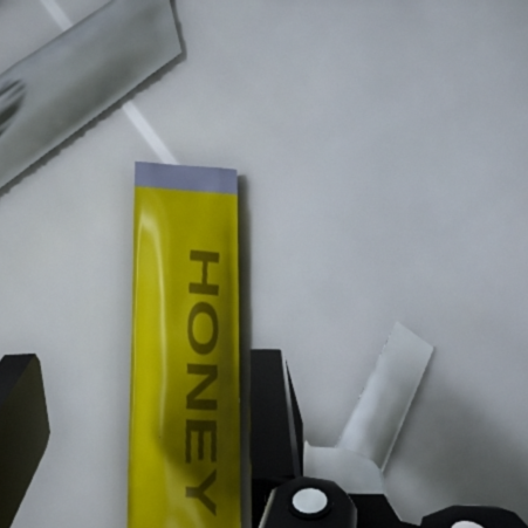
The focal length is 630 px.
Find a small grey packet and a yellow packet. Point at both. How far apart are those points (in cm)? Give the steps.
Small grey packet: at (114, 66), depth ≈ 16.2 cm
Yellow packet: at (175, 251), depth ≈ 15.7 cm
Offset across the image ≈ 5.0 cm
Depth offset = 16.2 - 15.7 = 0.5 cm
Distance = √(offset across the image² + depth offset²) = √(5.0² + 0.5²) = 5.0 cm
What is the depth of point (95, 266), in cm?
16.4
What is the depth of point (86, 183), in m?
0.165
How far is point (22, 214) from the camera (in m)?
0.165
